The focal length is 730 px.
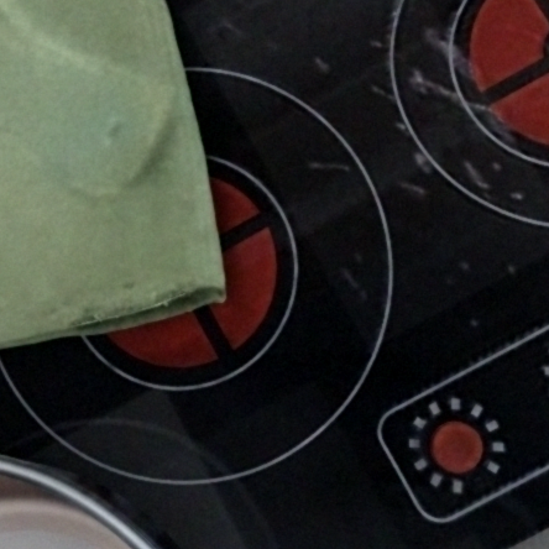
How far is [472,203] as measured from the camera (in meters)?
0.184

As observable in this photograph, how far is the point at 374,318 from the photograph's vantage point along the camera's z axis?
18.1 cm

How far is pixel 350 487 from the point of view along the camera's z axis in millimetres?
176

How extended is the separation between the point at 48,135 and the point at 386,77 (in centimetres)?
8.8

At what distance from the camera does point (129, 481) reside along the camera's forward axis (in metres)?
0.179

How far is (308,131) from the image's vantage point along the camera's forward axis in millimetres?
189

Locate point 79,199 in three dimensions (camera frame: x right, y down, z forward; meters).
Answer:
(-0.049, -0.019, 0.183)

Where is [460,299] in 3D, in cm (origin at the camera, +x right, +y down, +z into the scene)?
(4.5, 0.6, 18.1)

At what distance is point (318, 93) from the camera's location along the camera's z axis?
0.190m

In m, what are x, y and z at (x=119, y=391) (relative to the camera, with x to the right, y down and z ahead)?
(-0.039, 0.029, 0.183)

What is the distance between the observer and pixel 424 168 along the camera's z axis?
0.186 meters

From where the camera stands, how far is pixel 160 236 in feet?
0.587

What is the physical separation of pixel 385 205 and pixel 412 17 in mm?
50

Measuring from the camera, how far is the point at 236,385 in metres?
0.181

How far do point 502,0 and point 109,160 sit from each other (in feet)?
0.355
